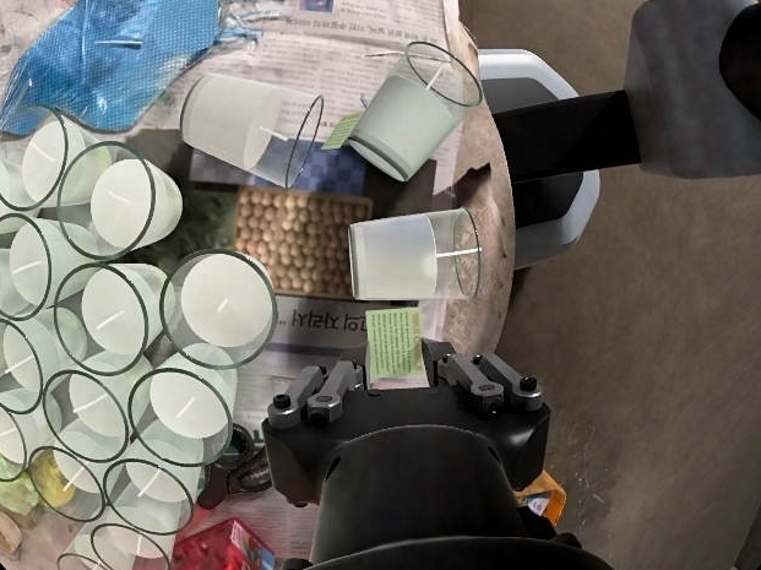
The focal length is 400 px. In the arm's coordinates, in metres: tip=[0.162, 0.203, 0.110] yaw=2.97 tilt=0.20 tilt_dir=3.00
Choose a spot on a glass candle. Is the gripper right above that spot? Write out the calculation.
Glass candle: pixel (428, 81)
Where the gripper would land: (370, 314)
Gap right in the picture ≈ 0.039 m
Gap up in the picture ≈ 0.164 m
Picture right, in the arm's axes = (cos(yaw), sin(yaw)) = (cos(2.97), sin(2.97)) = (-0.985, 0.171)
Picture up, in the arm's axes = (-sin(yaw), cos(yaw)) = (-0.171, -0.985)
Move = gap right · picture right + gap up · picture up = 0.039 · (-0.985, 0.171) + 0.164 · (-0.171, -0.985) = (-0.066, -0.155) m
Goal = tip + move = (0.162, 0.203) + (-0.066, -0.155) = (0.096, 0.048) m
Length of the move = √((-0.066)² + (-0.155)²) = 0.168 m
Lined up (within 0.02 m)? 0.168 ≥ 0.02, so no
